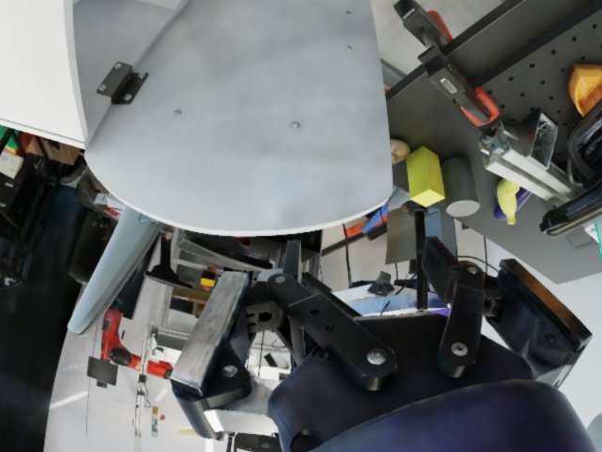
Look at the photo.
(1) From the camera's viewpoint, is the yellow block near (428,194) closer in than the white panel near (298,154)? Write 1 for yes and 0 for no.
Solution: 0
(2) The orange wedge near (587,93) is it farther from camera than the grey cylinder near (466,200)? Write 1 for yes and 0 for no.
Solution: 0
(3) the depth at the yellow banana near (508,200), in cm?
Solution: 34.3
